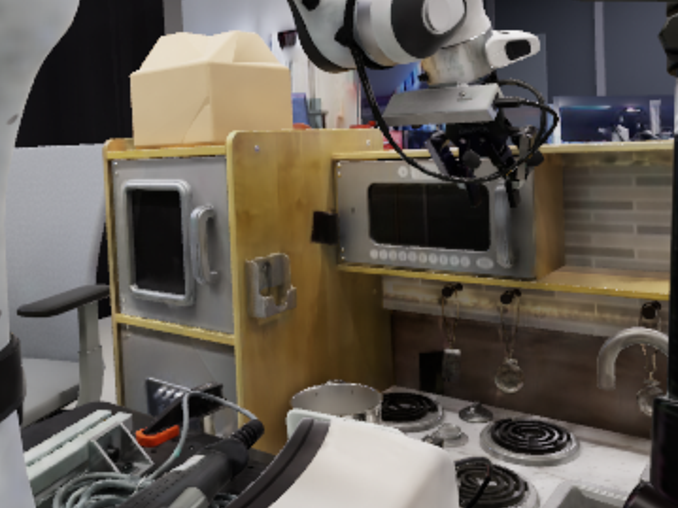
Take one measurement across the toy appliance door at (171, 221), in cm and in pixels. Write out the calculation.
True span ≈ 24.2 cm
Edge pixels: (169, 158), (176, 324)
Span in pixels = √((176 - 169)² + (324 - 158)²) = 166 px
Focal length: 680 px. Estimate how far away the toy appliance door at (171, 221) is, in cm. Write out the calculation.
Depth = focal length × true span / span in pixels = 680 × 24.2 / 166 = 99.1 cm
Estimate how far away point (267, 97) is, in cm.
101.6
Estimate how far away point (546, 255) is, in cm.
92.4
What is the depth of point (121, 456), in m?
0.614
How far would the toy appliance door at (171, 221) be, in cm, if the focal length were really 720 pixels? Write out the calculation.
Depth = focal length × true span / span in pixels = 720 × 24.2 / 166 = 105.0 cm
